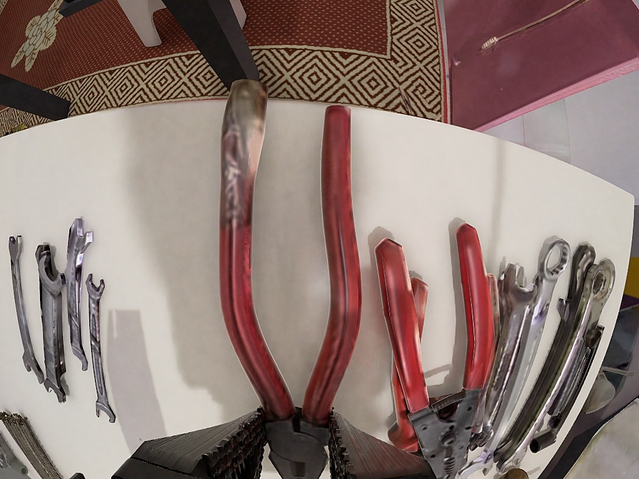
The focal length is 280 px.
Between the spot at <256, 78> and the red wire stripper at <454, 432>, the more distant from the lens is the spot at <256, 78>.
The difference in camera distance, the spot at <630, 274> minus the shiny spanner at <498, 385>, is 4.6 cm.
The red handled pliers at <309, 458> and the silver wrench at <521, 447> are 17.4 cm apart.
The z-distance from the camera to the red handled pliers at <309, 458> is 10.8 cm.
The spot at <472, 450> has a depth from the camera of 13.7 cm.
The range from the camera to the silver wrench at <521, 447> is 13.1 cm.
